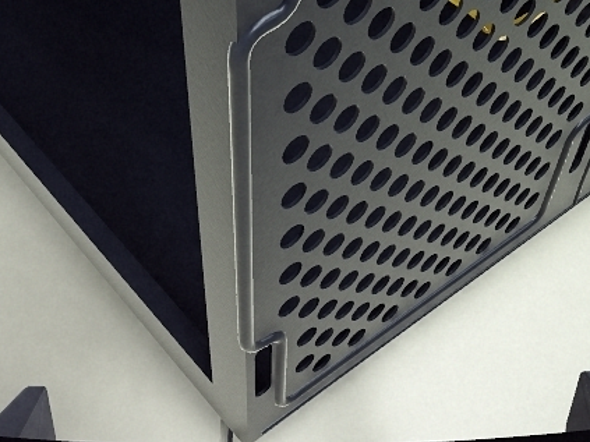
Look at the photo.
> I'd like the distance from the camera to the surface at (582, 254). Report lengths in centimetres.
The surface at (582, 254) appears at a camera distance of 26.0 cm.
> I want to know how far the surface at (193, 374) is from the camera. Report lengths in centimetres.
Along the camera's viewing axis, the surface at (193, 374) is 22.5 cm out.
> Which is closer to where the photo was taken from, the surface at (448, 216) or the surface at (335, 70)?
Of the surface at (448, 216) and the surface at (335, 70), nearest the camera position is the surface at (335, 70).
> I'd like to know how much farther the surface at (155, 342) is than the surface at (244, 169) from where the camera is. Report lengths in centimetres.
The surface at (155, 342) sits deeper in the scene than the surface at (244, 169), by 9.9 cm.
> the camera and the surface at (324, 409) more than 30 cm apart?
Nope
